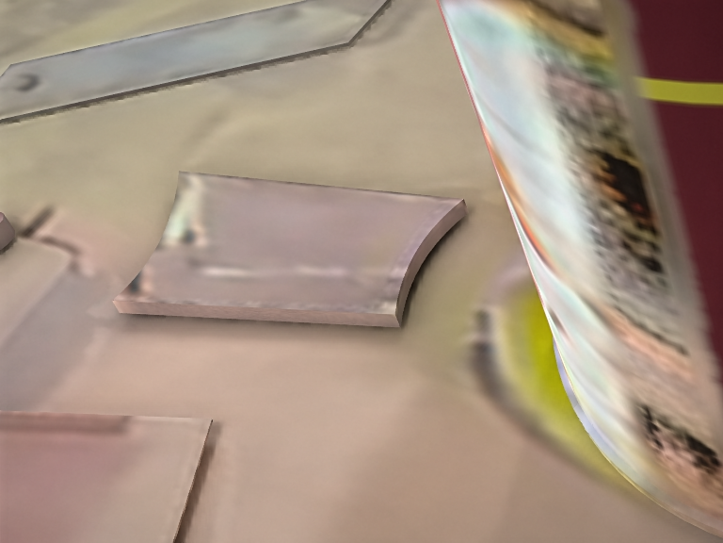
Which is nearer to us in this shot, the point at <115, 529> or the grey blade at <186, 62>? point at <115, 529>
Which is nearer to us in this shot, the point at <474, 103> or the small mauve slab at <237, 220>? point at <474, 103>
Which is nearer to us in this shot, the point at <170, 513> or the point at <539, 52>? point at <539, 52>
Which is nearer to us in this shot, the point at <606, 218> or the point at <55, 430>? point at <606, 218>
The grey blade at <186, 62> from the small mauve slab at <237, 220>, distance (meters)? 0.063
